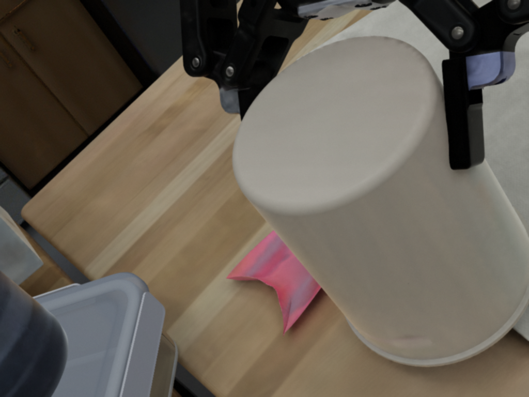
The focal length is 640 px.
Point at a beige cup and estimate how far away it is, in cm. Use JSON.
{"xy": [368, 216], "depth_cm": 21.1}
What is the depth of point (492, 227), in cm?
24.7
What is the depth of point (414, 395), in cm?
31.9
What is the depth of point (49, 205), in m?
0.638
